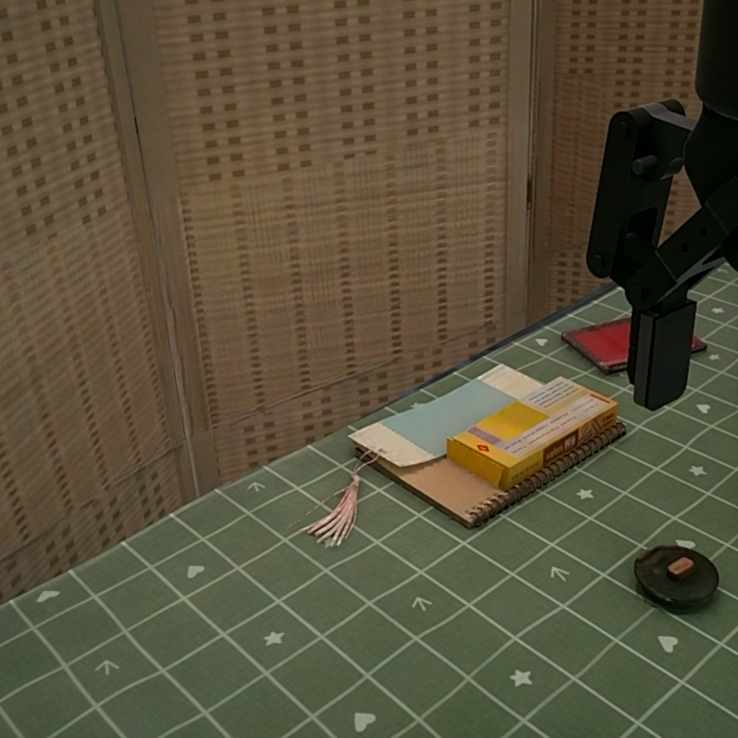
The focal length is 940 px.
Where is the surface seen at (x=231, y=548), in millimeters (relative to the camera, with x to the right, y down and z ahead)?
(-110, 143, 749)

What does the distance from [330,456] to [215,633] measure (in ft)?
0.748

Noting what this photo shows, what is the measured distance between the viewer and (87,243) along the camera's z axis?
0.871 metres

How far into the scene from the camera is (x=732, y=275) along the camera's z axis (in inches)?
45.43

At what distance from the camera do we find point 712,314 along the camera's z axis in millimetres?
1064

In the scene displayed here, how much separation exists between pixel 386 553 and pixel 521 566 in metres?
0.104

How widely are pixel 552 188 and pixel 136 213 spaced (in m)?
0.838

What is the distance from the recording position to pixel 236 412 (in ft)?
3.583

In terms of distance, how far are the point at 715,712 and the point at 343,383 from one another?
24.46 inches

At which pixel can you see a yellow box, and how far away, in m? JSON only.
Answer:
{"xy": [492, 439], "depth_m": 0.806}

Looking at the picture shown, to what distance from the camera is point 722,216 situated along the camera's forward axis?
0.274 m

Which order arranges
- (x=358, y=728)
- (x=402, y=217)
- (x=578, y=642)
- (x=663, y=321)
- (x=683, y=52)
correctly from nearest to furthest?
(x=663, y=321), (x=358, y=728), (x=578, y=642), (x=402, y=217), (x=683, y=52)

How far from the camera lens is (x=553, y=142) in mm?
1519

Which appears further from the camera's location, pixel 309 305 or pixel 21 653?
pixel 309 305

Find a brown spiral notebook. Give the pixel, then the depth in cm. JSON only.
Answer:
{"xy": [473, 499], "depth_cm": 77.3}

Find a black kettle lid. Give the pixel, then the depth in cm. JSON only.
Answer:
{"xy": [654, 567], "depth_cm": 68.1}

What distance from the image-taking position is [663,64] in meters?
1.413

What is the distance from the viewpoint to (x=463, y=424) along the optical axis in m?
0.868

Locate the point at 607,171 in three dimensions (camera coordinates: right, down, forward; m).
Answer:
(0.080, -0.066, 0.313)

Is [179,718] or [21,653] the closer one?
[179,718]
